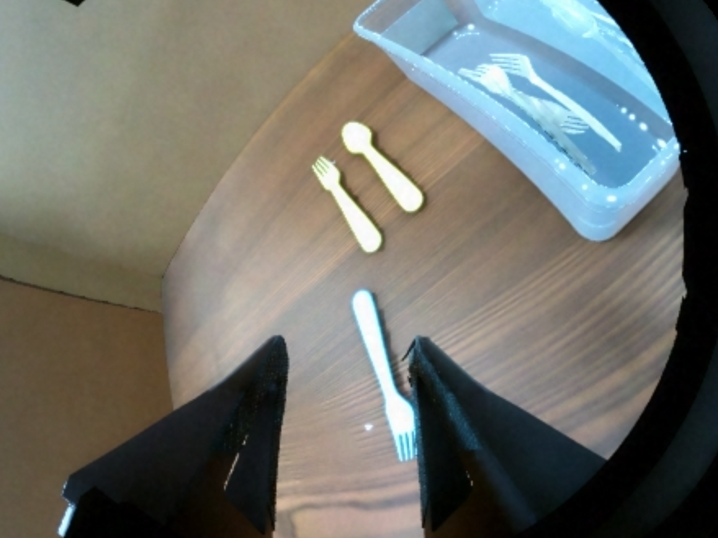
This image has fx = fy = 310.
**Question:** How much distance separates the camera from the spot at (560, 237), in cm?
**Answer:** around 19.4 centimetres

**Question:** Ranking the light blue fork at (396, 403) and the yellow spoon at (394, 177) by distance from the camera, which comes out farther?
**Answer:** the yellow spoon

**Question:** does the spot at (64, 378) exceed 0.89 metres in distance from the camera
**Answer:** nope

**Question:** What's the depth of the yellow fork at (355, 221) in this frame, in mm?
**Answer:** around 310 millimetres

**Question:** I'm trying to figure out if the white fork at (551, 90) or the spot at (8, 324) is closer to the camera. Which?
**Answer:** the white fork at (551, 90)

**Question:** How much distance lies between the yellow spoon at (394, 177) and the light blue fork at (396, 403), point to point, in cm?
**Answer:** around 20.7 centimetres

